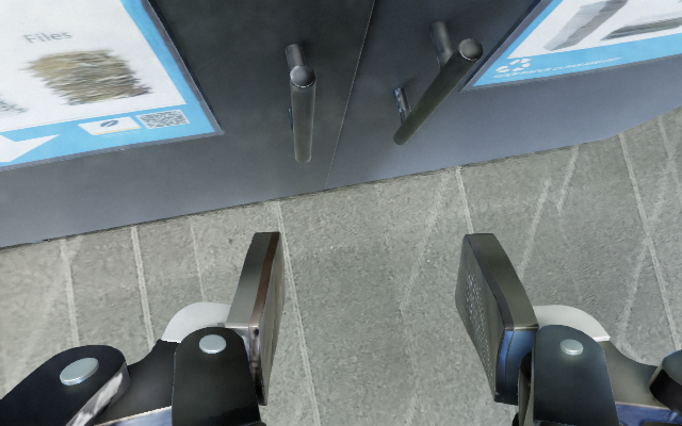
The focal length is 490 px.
**In this picture, how far from the camera is the spot at (33, 345)? (Unit: cm)**
approximately 73.5 cm

**What's the length of the vector from the spot at (161, 162) to the spot at (261, 44)? (Unit: cm)**
approximately 21.0 cm

**Which is the more faraway one, the spot at (161, 162) or the spot at (469, 194)?**
the spot at (469, 194)

**Is the spot at (148, 395) further away from the camera than the spot at (271, 132)? Yes or no?**
no

